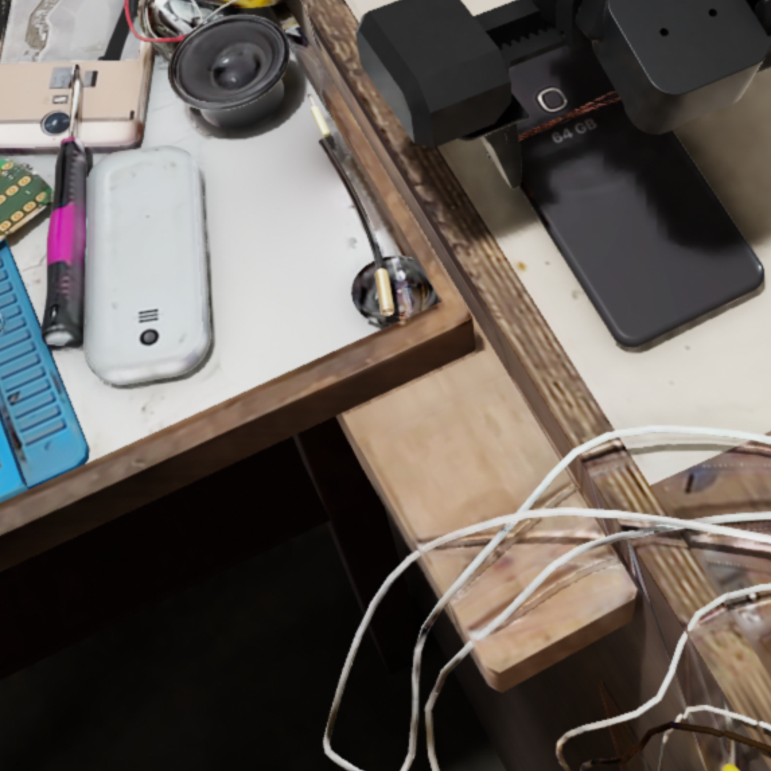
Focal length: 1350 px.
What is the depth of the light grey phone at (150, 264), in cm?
56.9
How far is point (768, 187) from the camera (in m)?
0.602
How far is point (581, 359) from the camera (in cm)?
56.1
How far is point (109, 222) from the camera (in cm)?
58.6
